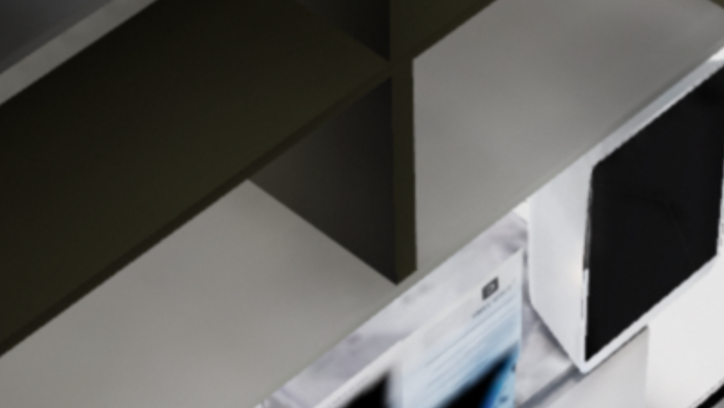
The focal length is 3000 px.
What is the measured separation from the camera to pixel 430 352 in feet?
11.282

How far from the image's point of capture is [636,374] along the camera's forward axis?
389.5cm

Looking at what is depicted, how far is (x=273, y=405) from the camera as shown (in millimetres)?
3795

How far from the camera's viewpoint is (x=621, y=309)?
3745mm
